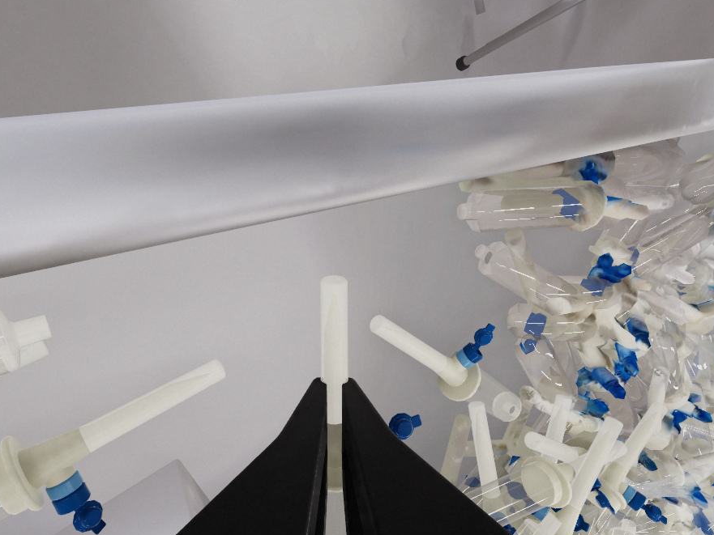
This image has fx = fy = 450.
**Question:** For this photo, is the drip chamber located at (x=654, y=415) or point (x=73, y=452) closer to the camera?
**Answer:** point (x=73, y=452)

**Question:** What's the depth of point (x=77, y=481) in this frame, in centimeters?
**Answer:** 10.3

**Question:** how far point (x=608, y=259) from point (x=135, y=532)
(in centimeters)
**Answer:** 18.8

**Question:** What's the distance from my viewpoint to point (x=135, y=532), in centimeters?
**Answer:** 11.2

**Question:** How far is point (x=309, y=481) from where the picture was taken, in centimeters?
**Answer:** 6.3

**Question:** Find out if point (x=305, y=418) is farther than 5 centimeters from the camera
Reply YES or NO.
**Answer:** YES

